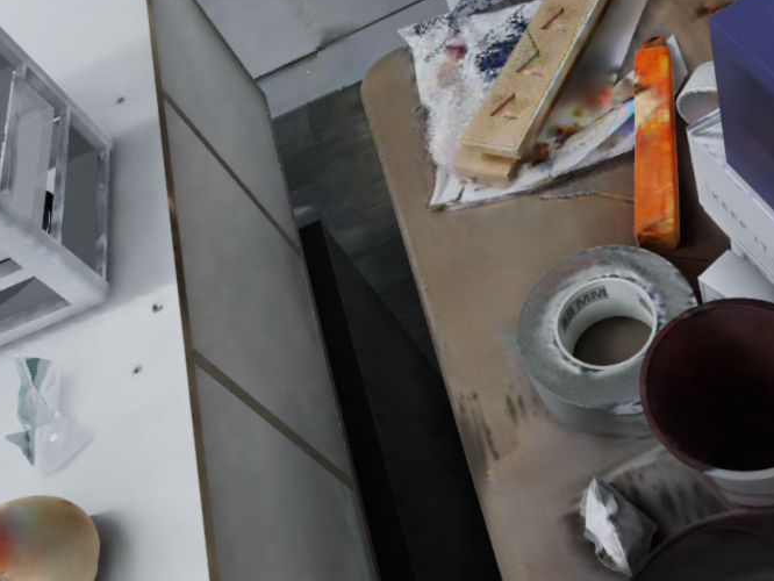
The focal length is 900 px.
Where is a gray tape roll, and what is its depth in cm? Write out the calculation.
Location: (601, 402)
Edge pixels: (567, 425), (630, 246)
Apparent size = sqrt((630 - 567)^2 + (425 - 246)^2) = 190 px
Physical size ≈ 12.1 cm
Distance = focal length * physical size / apparent size = 900 * 12.1 / 190 = 57.3 cm
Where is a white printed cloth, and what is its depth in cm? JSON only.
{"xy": [486, 43], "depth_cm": 80.4}
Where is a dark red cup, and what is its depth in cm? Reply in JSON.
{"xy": [733, 400], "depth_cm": 50.7}
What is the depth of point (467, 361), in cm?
63.3
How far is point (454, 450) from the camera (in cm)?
126.1
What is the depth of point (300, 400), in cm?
82.2
